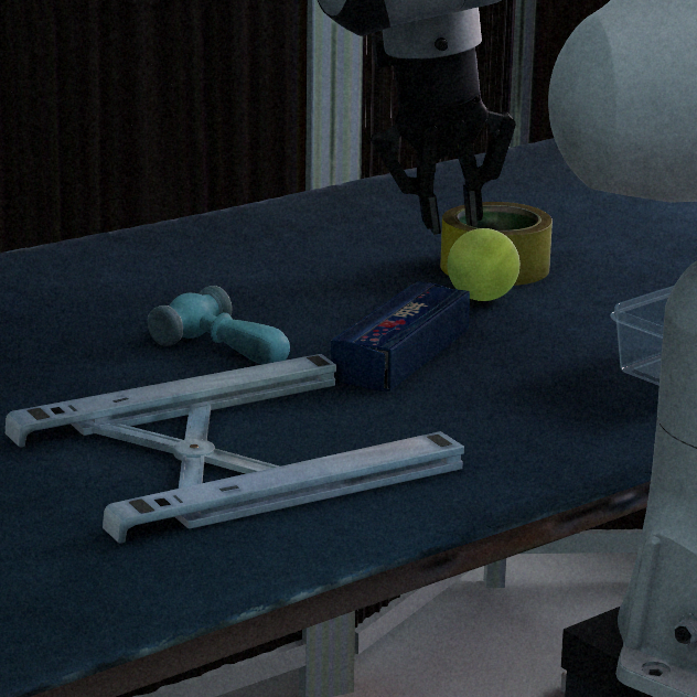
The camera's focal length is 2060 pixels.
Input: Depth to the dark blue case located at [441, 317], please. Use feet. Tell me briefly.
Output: The camera is separated from the dark blue case located at [441, 317] by 5.6 ft.
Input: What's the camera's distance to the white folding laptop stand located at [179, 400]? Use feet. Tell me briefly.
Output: The white folding laptop stand located at [179, 400] is at a depth of 5.2 ft.
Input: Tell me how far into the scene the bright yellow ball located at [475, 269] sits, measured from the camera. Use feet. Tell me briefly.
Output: The distance from the camera to the bright yellow ball located at [475, 269] is 5.9 ft.
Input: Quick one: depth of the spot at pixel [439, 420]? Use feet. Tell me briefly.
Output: The z-distance from the camera to the spot at pixel [439, 420] is 5.2 ft.
